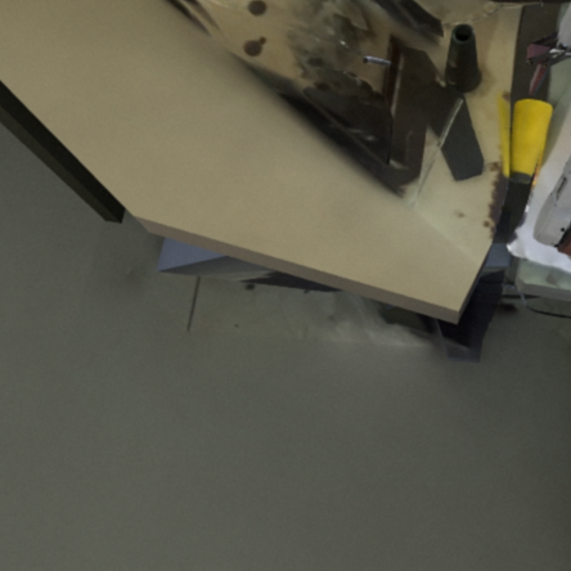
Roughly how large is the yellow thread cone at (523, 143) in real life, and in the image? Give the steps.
Real size ≈ 11.9 cm
Edge pixels: (514, 182), (535, 100)
Size in the image = √((535 − 514)² + (182 − 100)²) = 85 px
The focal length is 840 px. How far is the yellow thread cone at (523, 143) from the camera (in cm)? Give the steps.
Distance from the camera = focal length × real size / size in the image = 840 × 11.9 / 85 = 117.6 cm
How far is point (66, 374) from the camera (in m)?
2.092
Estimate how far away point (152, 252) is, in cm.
213.4
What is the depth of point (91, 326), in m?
2.115
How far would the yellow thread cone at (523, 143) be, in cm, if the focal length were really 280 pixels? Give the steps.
Distance from the camera = focal length × real size / size in the image = 280 × 11.9 / 85 = 39.2 cm
